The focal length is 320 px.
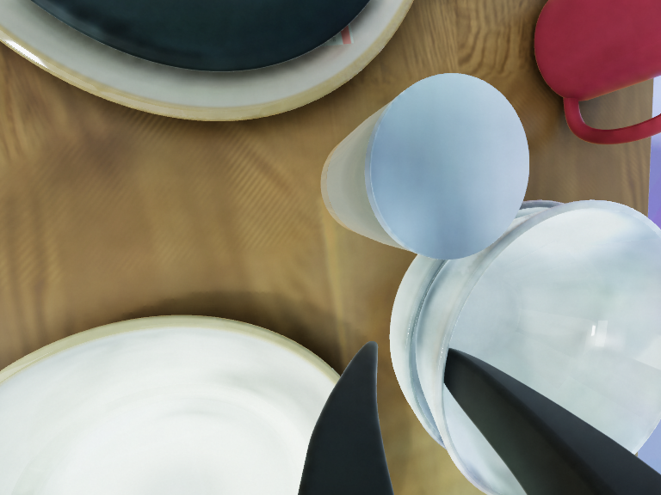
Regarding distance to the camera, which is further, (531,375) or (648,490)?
(531,375)

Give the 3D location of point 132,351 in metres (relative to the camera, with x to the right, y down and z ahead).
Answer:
(-0.106, 0.055, 0.169)

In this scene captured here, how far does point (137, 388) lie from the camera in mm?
178

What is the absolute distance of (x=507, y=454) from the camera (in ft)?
0.321

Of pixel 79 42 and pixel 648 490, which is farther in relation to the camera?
pixel 79 42

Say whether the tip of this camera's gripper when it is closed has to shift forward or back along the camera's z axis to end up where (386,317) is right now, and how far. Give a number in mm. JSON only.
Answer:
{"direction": "forward", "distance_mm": 81}

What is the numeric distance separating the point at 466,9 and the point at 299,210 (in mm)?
176

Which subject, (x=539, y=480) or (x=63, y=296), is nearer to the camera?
(x=539, y=480)

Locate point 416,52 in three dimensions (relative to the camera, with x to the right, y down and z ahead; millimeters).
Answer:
(56, -128, 208)

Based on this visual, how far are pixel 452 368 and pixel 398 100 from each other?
0.356ft

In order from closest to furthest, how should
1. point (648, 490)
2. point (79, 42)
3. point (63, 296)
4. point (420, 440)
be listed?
point (648, 490), point (79, 42), point (63, 296), point (420, 440)

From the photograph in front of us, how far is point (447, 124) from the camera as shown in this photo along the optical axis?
11.8cm

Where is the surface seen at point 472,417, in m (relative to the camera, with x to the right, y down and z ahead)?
(0.053, 0.063, 0.118)

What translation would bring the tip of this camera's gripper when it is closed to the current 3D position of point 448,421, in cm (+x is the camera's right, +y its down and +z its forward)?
(2.6, 4.3, 2.5)

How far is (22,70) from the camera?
0.520ft

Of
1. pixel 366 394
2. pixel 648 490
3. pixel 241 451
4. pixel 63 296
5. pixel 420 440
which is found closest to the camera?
pixel 648 490

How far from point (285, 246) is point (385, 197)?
102 millimetres

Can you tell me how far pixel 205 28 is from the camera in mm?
153

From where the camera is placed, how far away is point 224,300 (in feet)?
0.648

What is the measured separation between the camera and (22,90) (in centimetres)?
16.0

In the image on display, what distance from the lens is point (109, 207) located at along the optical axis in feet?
0.576

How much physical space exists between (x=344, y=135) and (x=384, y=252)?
0.082m

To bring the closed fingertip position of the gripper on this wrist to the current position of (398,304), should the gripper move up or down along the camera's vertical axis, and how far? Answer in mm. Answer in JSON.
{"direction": "up", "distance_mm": 19}

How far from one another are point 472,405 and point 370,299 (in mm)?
110

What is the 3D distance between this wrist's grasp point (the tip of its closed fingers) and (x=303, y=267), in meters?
0.091

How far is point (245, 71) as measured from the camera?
166 millimetres

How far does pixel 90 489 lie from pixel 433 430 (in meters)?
0.202
